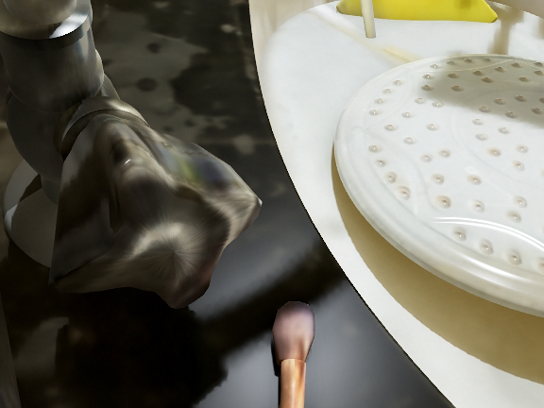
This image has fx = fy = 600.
- Tell me how far it is between the metallic tap knob at column 121, row 193 and point column 99, row 176. Give it in centimetres. Return JSON.
- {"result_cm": 1.7}
- Range to the thin cream strip at column 366, row 16 in centimetres? Return JSON.
- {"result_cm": 36.2}
- Along the viewing direction, how far away is the metallic tap knob at column 121, row 193 in centimetres? Return JSON.
- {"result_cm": 11.0}
- checking depth order, point column 28, row 66 or the makeup brush at column 294, row 356 nearer the camera? Return JSON.
- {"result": "point column 28, row 66"}
- which one closer to camera, point column 61, row 60 or point column 472, row 200? Return JSON.
- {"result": "point column 61, row 60"}
- Estimate how far from the lens point column 479, row 272 is. Give it in centimetres. Return JSON.
- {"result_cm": 22.2}
